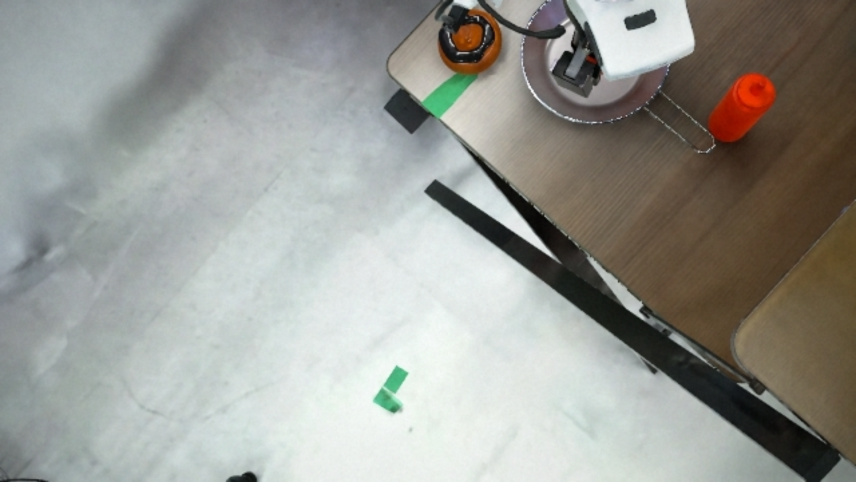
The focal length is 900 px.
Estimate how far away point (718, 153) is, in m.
0.82
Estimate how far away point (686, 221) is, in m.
0.81
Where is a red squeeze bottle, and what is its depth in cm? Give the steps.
Pixel: (740, 109)
Edges: (726, 92), (755, 121)
Apparent span = √((755 − 726)² + (121 − 92)²) = 41 px
Real span ≈ 3.4 cm
Distance = focal length × real span / apparent span = 900 × 3.4 / 41 = 74.6 cm
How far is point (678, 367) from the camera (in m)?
0.82
